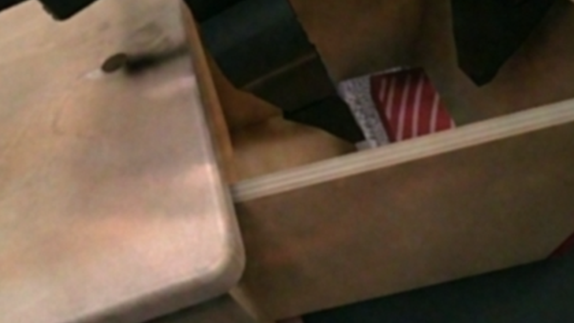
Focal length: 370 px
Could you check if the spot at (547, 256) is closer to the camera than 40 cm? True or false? true
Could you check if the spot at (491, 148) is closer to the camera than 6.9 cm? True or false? false
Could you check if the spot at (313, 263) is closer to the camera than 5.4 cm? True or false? false
